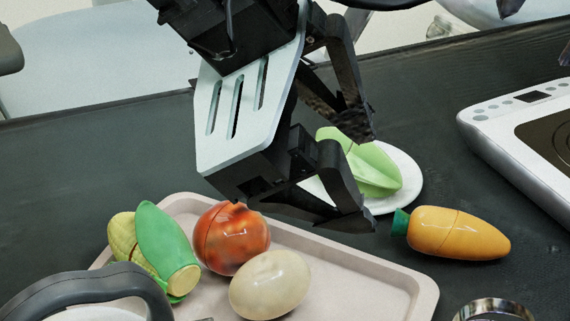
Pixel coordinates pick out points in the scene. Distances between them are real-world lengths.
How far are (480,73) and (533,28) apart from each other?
0.11 m

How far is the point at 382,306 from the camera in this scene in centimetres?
67.9

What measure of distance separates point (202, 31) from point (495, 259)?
0.34m

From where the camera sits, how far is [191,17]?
47.5 cm

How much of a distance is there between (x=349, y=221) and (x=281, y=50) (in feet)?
0.33

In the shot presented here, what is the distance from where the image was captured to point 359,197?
1.700 feet

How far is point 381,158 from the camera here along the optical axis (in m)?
0.76

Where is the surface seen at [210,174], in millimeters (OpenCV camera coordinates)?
(-34, 6, 462)

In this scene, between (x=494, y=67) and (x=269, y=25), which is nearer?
(x=269, y=25)

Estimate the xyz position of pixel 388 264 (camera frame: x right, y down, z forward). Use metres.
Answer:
(0.072, 0.072, 0.698)

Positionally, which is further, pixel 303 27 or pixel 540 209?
pixel 540 209

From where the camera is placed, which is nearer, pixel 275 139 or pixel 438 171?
pixel 275 139

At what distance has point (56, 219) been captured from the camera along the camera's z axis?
0.75m

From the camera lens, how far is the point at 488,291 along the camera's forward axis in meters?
0.70

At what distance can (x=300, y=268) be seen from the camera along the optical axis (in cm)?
65.4

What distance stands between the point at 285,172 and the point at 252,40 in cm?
6.8

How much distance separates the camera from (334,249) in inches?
27.99

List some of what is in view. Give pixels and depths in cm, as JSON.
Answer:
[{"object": "carrot", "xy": [437, 224], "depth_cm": 70.6}, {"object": "round food", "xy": [260, 292], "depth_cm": 63.8}]
